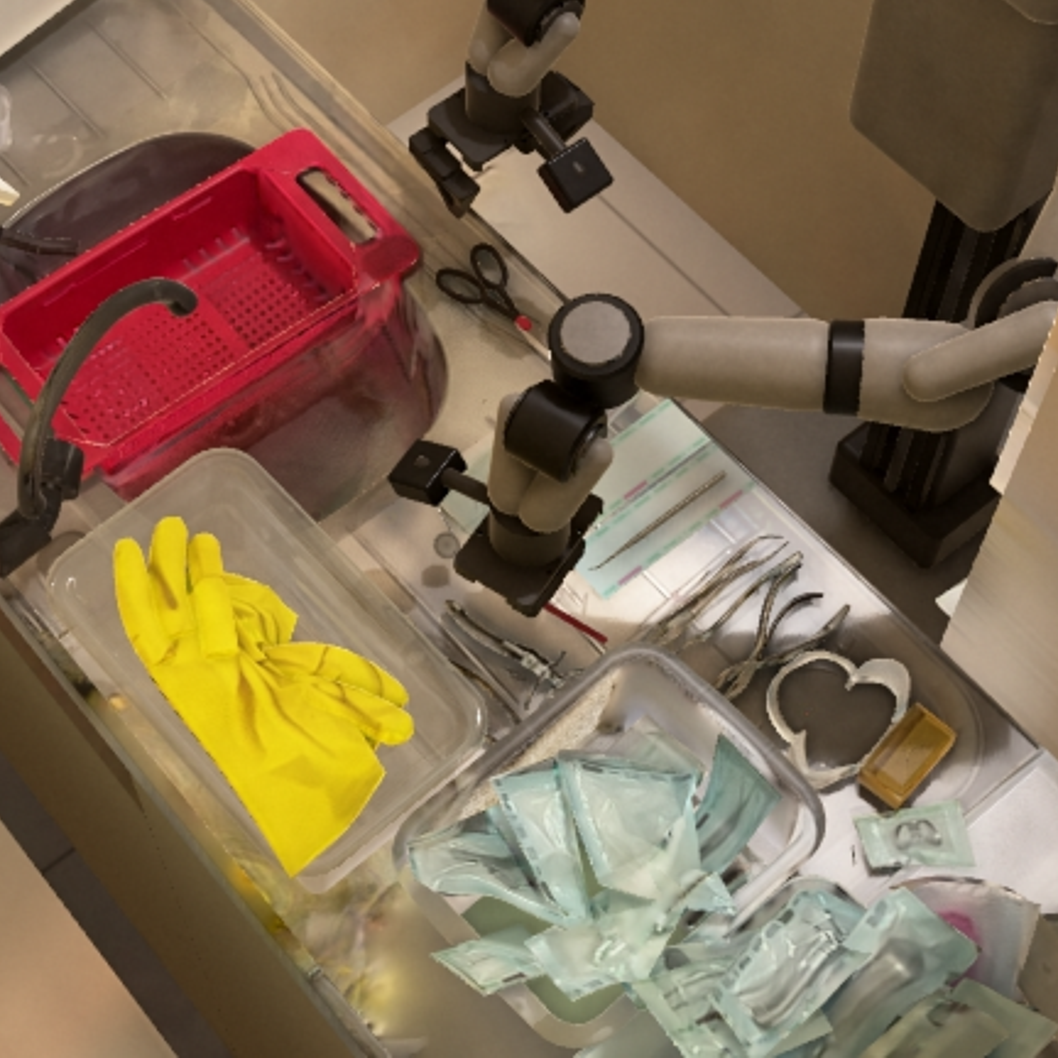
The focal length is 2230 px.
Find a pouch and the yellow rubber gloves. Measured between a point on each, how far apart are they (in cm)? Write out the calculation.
Pouch: at (721, 831), depth ≈ 155.5 cm
Yellow rubber gloves: at (273, 706), depth ≈ 149.0 cm
Gap in the image plane ≈ 32.6 cm
Depth gap = 155.5 - 149.0 = 6.5 cm
Straight-line distance = √(gap in the image plane² + depth gap²) = √(32.6² + 6.5²) = 33.2 cm
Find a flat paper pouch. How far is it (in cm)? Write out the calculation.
Pixel: (652, 505)
Edge pixels: (583, 577), (736, 463)
Apparent size = √((736 - 583)² + (577 - 463)²) = 191 px
True size ≈ 15.5 cm
Depth = focal length · true size / apparent size = 2230 · 15.5 / 191 = 181.0 cm
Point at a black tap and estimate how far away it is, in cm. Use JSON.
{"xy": [11, 547], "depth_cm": 163.0}
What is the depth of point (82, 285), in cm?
187.8
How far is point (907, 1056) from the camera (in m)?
1.415
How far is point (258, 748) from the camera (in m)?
1.479
